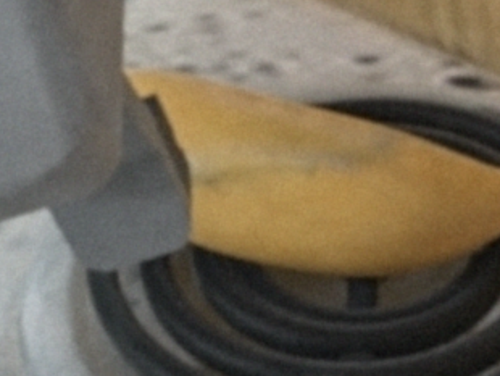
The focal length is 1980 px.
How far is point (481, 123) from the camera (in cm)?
39.8
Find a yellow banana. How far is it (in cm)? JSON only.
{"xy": [341, 205], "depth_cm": 34.2}
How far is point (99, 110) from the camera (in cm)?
20.8
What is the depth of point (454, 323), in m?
0.352
